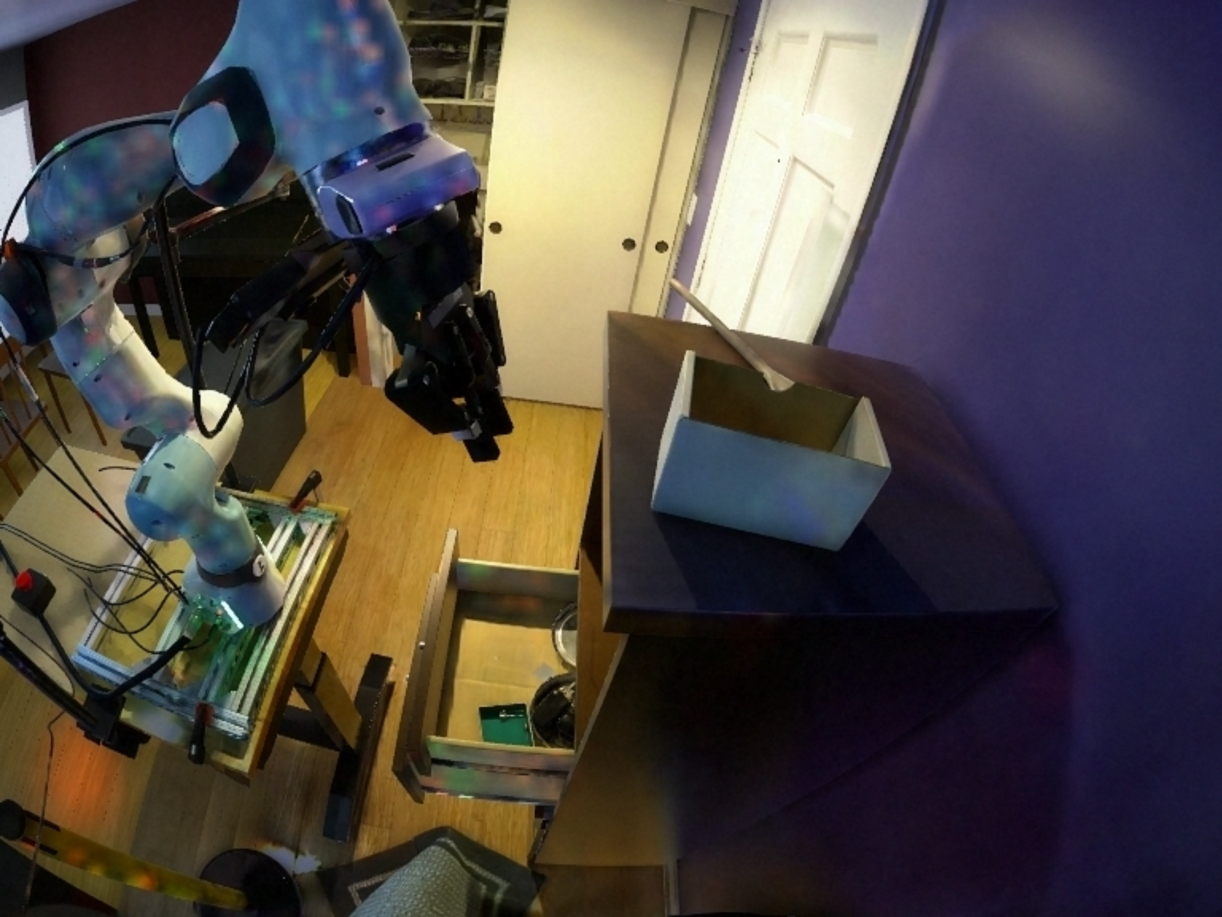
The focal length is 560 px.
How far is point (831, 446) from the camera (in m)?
0.420
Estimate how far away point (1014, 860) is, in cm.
34.1
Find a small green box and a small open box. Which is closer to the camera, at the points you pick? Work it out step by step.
Small green box: at (490, 734), depth ~ 70.0 cm
Small open box: at (754, 472), depth ~ 34.2 cm
Comparison: 34.2 < 70.0
Closer to the camera: small open box
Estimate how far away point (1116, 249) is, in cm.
33.5
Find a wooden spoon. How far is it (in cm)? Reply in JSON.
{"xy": [775, 382], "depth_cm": 51.8}
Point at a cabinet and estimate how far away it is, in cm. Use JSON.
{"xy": [759, 699], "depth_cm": 43.2}
